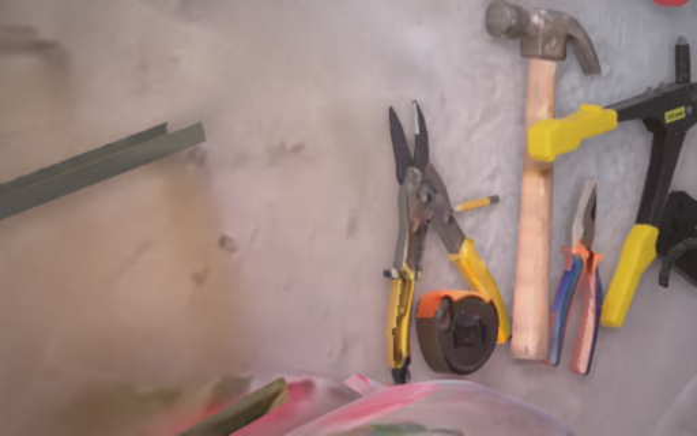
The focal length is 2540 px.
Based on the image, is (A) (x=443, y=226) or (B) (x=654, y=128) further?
(B) (x=654, y=128)

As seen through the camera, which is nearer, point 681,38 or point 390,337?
point 390,337

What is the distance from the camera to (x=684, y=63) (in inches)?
97.05

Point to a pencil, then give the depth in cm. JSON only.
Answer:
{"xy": [462, 206], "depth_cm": 228.9}

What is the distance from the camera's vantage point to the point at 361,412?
2.075 metres

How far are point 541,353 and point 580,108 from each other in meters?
0.231

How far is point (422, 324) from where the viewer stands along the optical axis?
7.380ft

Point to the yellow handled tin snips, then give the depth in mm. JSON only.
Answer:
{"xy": [425, 200], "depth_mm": 2248}

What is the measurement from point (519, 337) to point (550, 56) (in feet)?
0.851

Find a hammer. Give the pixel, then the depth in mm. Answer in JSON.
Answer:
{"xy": [505, 19], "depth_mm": 2295}

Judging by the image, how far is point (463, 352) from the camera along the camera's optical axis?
7.400ft

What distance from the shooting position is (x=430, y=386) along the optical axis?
2104 mm

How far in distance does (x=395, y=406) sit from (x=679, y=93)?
55.0 cm

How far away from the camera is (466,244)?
89.77 inches

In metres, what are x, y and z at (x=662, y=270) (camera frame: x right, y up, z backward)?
(0.301, -0.050, -2.437)

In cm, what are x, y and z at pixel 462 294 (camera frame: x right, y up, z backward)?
(10.1, -6.8, -225.4)

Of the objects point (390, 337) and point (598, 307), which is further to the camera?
point (598, 307)

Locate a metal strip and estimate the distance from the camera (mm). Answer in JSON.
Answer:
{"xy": [119, 158], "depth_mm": 1978}

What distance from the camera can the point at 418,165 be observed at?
2245mm

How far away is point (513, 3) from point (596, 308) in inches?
12.00

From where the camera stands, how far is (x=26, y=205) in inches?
75.59
